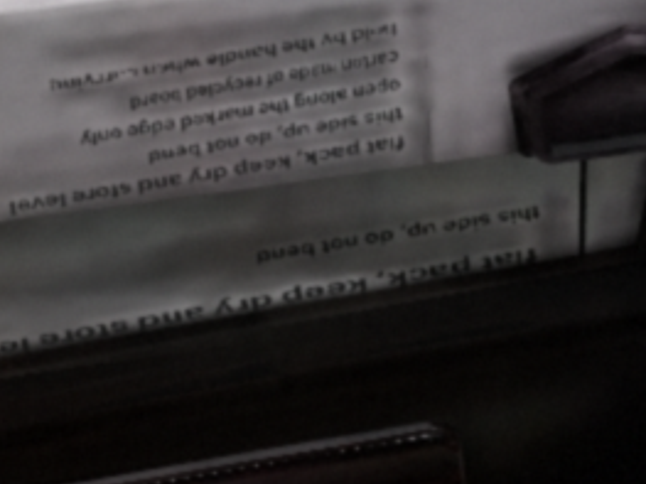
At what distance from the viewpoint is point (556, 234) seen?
125.6 cm

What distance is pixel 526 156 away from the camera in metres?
1.210

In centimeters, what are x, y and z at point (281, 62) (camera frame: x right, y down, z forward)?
(-0.7, -3.0, 118.5)

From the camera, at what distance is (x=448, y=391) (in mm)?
1264

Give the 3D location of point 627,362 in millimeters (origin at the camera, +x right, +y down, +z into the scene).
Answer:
(55, 22, 1269)

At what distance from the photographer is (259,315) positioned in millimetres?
1251

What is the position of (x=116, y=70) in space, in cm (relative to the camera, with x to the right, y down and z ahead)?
(-3.5, -2.9, 117.9)

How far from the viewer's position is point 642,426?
1.284m

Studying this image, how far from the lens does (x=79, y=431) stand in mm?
1247

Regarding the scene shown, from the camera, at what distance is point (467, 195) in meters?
1.244

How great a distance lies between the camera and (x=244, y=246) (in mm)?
1240

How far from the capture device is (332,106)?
1194 millimetres
